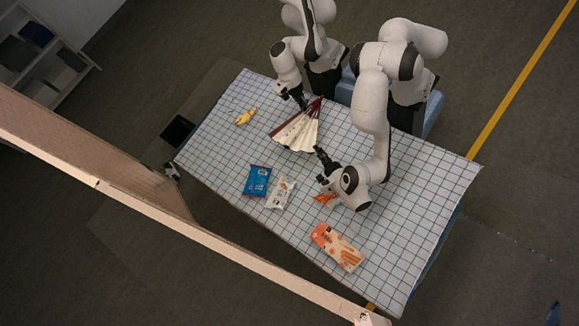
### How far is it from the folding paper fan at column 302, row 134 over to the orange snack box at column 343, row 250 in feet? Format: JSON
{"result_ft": 1.7}

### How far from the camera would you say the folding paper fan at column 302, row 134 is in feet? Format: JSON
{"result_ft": 4.7}

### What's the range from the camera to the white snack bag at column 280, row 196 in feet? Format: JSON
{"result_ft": 4.8}

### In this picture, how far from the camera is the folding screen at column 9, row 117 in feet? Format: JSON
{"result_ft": 4.3}

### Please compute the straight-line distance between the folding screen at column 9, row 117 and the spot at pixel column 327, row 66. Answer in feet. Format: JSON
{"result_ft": 4.8}

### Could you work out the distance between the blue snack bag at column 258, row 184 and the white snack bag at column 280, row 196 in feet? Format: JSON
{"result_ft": 0.4}

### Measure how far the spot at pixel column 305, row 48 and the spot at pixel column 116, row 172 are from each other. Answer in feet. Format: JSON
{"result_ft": 4.2}

